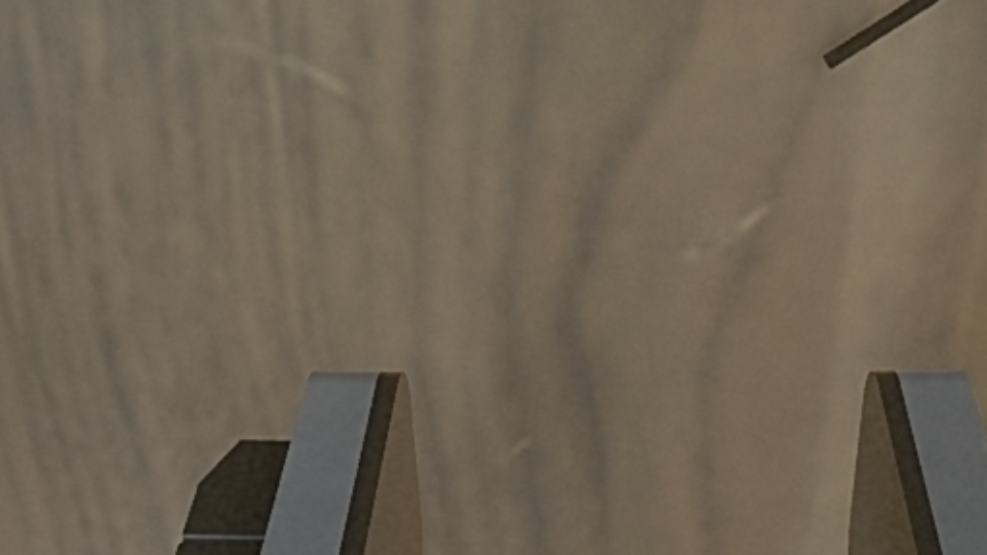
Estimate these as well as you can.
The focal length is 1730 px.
Input: How much reach is still needed along the approach axis to get level with the point at (155, 180) in inches? Tell me briefly.
Output: Estimated 3 inches.
Input: what's the forward distance to the point at (781, 29) from the fingertips along the gripper's pointing direction
(in inches) Tell me briefly.
Output: Estimated 3 inches.
Input: left/right distance from the fingertips to the point at (155, 180)
(in inches) Tell me briefly.
Output: Approximately 2 inches to the left.
Input: is the point at (781, 29) on the gripper's right side
(yes/no)
Output: Yes
